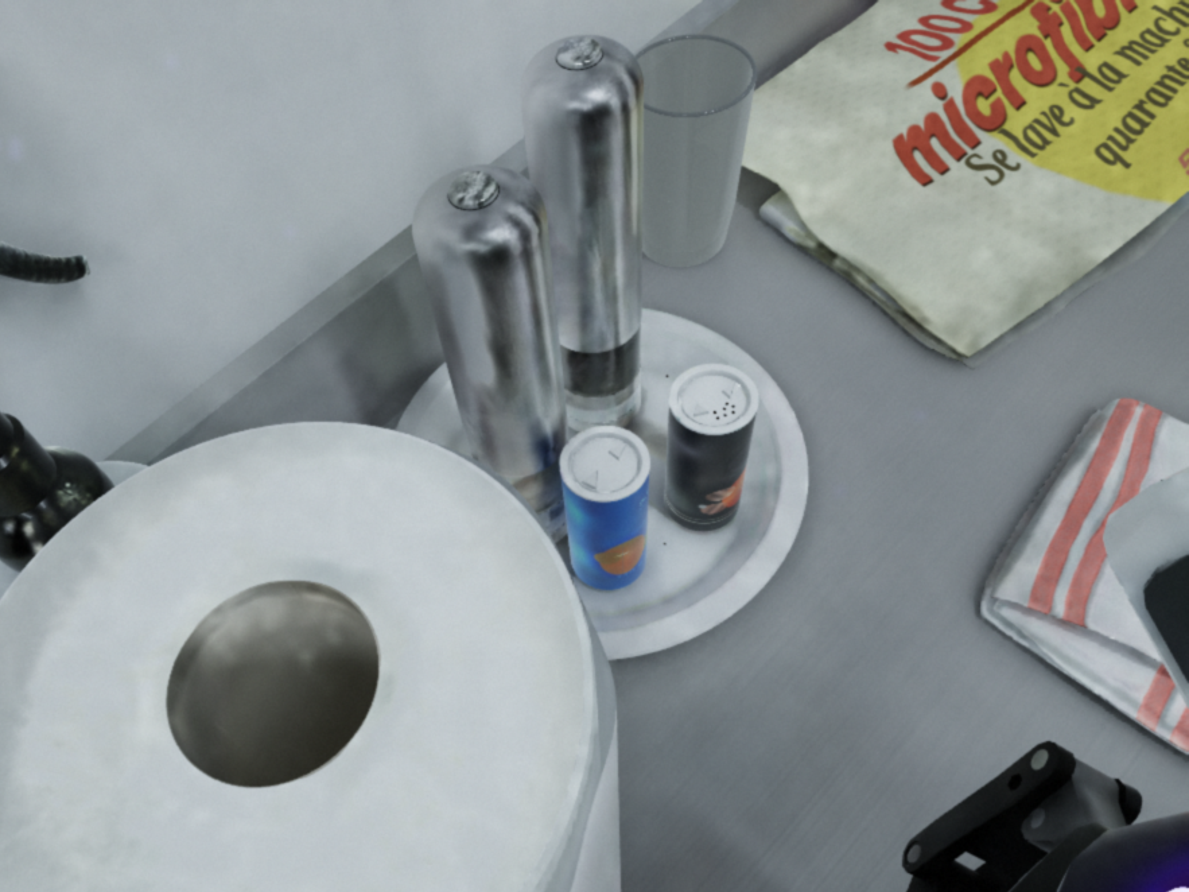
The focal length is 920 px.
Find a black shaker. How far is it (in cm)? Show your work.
Location: (718, 403)
Endpoints: (666, 444), (749, 449)
Size in the image = sqrt((749 - 666)**2 + (449 - 444)**2) = 83 px
True size ~ 3.9 cm
Depth = focal length * true size / size in the image = 920 * 3.9 / 83 = 43.2 cm
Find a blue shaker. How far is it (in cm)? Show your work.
Location: (616, 561)
Endpoints: (564, 507), (647, 507)
Size in the image = 647 - 564 = 83 px
True size ~ 3.8 cm
Depth = focal length * true size / size in the image = 920 * 3.8 / 83 = 42.1 cm
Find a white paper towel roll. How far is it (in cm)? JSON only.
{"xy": [198, 658], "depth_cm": 18.7}
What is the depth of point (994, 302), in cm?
53.4
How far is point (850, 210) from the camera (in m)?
0.58
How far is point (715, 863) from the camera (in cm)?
40.8
